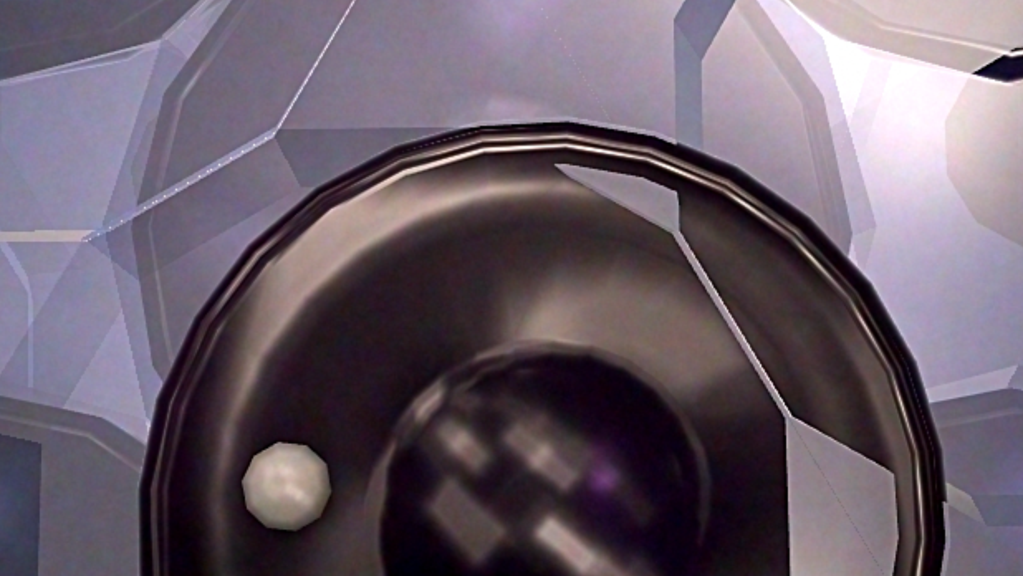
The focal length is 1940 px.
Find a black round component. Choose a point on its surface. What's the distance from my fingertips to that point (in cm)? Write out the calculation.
Where the fingertips would meet: pixel (517, 532), depth ≈ 9.2 cm
Black round component: pixel (509, 565), depth ≈ 10.5 cm
Forward = object depth - fingertip depth = 10.5 - 9.2 = 1.3 cm
Right of the fingertips ≈ -0.1 cm
Down from the fingertips ≈ 0.3 cm
Distance = √(forward² + right² + down²) = √(1.3² + (-0.1)² + 0.3²) = 1.3 cm
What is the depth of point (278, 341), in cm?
11.0
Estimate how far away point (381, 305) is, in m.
0.110
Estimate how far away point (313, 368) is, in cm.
11.0
